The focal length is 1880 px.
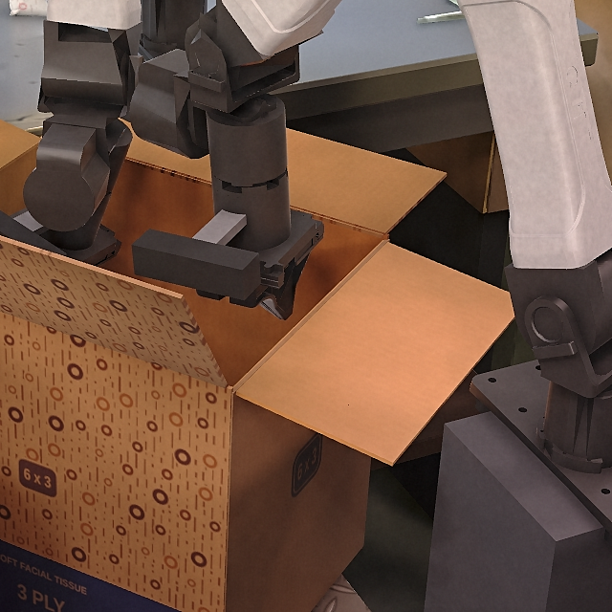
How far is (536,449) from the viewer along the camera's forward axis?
1.264 m

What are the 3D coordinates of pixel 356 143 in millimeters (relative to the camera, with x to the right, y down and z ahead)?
(49, -159, 1845)

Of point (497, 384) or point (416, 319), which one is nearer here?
point (497, 384)

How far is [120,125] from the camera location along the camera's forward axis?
1.522 metres

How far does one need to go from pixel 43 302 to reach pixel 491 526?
35.0 cm

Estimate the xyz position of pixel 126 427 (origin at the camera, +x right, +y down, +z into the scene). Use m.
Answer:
(-0.131, 0.089, 1.376)

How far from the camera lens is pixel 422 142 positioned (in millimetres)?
1882

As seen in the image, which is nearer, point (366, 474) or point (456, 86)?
point (366, 474)

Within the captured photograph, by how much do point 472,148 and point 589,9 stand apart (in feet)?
0.680

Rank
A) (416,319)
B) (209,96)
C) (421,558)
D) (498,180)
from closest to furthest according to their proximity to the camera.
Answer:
(209,96), (416,319), (498,180), (421,558)

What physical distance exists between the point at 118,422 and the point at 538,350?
34.0 centimetres

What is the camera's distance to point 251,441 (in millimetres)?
1367

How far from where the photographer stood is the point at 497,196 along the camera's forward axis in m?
2.172

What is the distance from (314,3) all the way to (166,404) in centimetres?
30.7

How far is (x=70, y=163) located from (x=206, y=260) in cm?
17.4

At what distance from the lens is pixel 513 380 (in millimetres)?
1330

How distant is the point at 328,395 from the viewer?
4.360ft

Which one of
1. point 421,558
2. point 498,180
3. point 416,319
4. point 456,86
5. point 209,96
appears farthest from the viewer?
point 421,558

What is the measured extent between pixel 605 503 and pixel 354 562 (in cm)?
120.4

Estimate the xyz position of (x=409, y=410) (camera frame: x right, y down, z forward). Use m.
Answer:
(0.073, 0.074, 1.329)

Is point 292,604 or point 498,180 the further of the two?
point 498,180

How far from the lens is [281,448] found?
1.426 meters

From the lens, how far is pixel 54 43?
1.464 m
